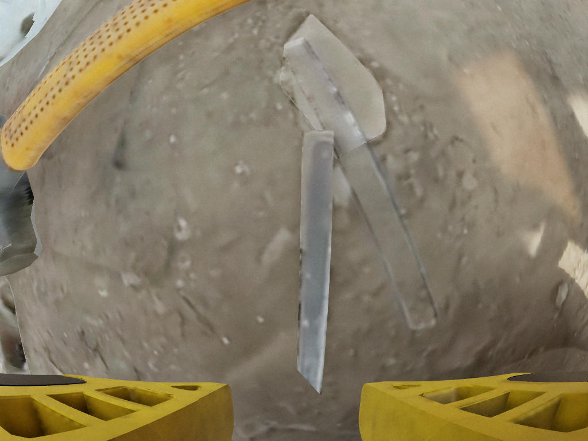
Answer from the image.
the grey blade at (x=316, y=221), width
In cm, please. 1.1 cm
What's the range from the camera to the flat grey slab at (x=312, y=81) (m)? 0.098 m
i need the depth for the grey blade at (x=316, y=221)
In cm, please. 10.1 cm
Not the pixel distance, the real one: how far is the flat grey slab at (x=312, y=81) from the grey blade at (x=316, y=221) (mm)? 55 mm
